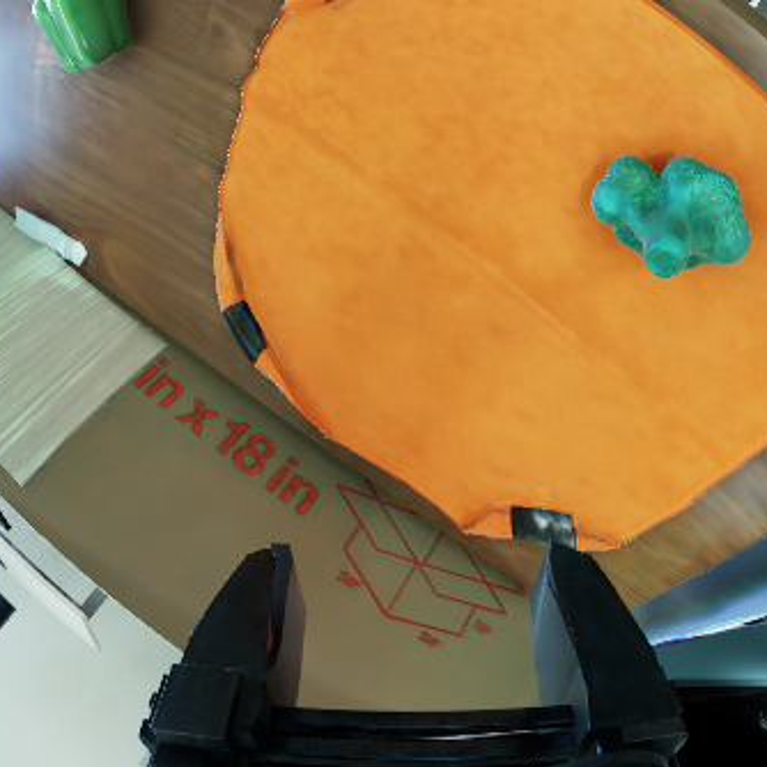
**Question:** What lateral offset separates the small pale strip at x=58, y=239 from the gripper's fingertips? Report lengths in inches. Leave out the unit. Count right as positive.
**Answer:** -10.9

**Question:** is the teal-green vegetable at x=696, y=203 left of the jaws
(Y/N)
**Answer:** N

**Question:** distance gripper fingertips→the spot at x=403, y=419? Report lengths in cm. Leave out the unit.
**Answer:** 20.6

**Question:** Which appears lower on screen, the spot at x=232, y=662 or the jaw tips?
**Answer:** the spot at x=232, y=662

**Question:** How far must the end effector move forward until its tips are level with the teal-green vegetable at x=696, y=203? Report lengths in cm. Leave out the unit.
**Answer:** 8.7

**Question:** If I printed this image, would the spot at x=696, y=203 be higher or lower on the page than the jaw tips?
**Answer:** higher

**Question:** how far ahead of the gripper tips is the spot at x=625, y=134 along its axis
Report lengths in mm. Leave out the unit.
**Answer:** 122

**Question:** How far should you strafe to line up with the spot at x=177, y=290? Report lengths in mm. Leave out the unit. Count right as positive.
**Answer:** -158

